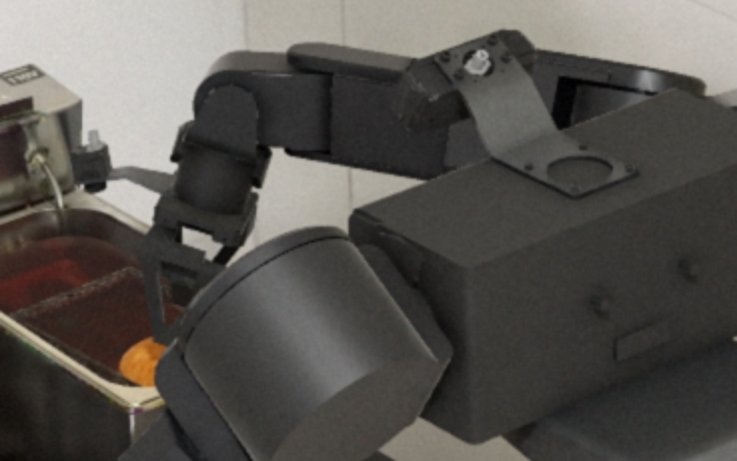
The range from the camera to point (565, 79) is 3.29m.
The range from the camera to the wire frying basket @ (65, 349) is 3.51m.
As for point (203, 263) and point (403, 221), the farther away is point (203, 263).
